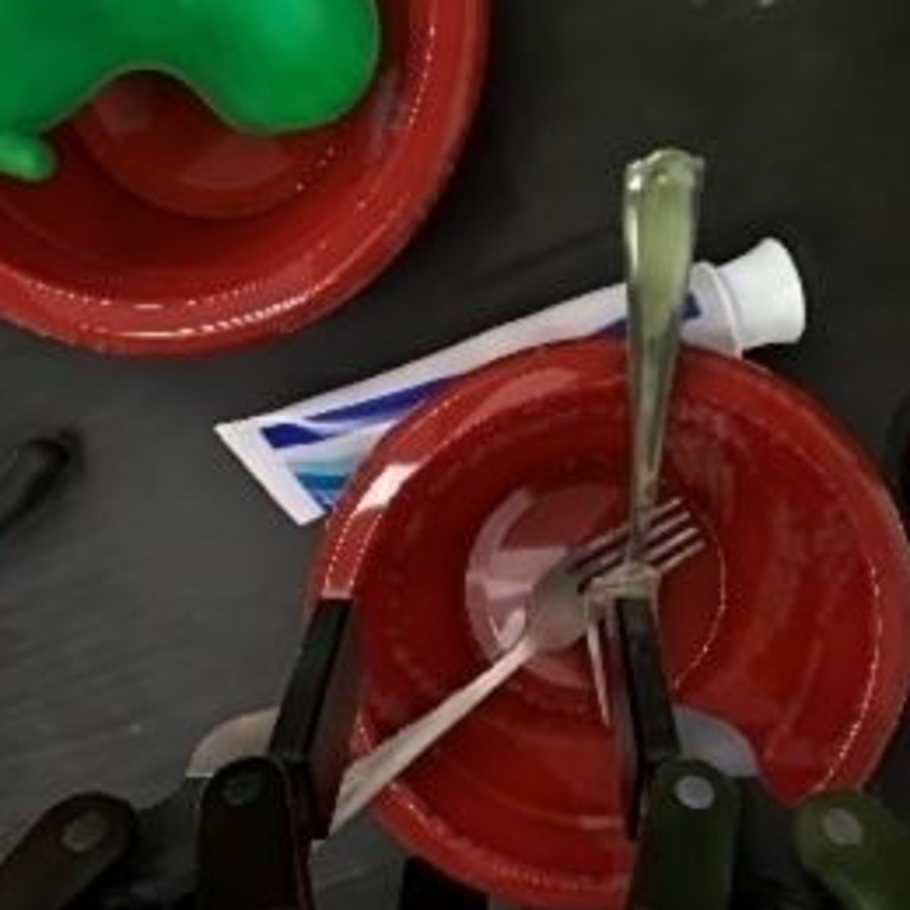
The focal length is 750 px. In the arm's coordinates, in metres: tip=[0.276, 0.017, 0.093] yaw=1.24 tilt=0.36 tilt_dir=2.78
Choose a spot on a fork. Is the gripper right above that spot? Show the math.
Fork: pixel (663, 187)
Going straight down, the gripper lands at: (496, 505)
Gap right in the image ≈ 0.038 m
Gap up in the image ≈ 0.088 m
Image right, in the arm's axes = (cos(yaw), sin(yaw)) = (cos(1.24), sin(1.24)) = (0.325, 0.946)
Image up, in the arm's axes = (-sin(yaw), cos(yaw)) = (-0.946, 0.325)
Move = gap right × image right + gap up × image up = 0.038 × (0.325, 0.946) + 0.088 × (-0.946, 0.325) = (-0.071, 0.065) m
Goal = tip + move = (0.276, 0.017) + (-0.071, 0.065) = (0.205, 0.082) m
Distance to move = √((-0.071)² + 0.065²) = 0.096 m
Lined up (within 0.02 m)? 0.096 ≥ 0.02, so no
